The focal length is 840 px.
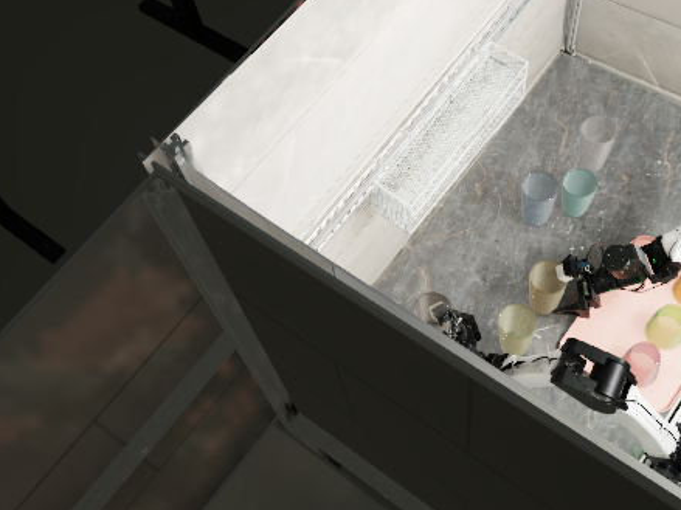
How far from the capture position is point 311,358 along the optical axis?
1.42 metres

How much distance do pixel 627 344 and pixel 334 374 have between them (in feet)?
2.72

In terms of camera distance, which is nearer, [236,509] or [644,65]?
[236,509]

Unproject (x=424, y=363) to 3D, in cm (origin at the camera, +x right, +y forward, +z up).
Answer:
(10.2, 101.9, -13.3)

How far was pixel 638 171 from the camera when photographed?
6.929 ft

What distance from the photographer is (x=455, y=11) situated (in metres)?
1.68

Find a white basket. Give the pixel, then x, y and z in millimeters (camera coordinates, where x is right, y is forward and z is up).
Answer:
(374, 199), at (71, 1756, 116)

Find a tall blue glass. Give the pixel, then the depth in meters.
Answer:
(537, 183), 2.022 meters

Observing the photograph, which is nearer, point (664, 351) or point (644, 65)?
point (664, 351)

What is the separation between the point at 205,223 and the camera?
1.17m

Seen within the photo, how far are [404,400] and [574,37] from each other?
4.836 ft

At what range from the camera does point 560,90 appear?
2259 mm

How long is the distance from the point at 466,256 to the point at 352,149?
564mm

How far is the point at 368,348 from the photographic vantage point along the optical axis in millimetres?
1128

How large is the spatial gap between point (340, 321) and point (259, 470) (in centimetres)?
86.8

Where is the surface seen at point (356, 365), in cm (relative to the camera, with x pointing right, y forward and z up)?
(2.3, 124.8, -16.5)

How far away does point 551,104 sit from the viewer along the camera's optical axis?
2.24m

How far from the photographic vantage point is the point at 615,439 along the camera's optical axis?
1.80m

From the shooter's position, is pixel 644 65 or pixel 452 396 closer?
pixel 452 396

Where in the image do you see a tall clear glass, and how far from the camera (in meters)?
(594, 151), 2.029 meters
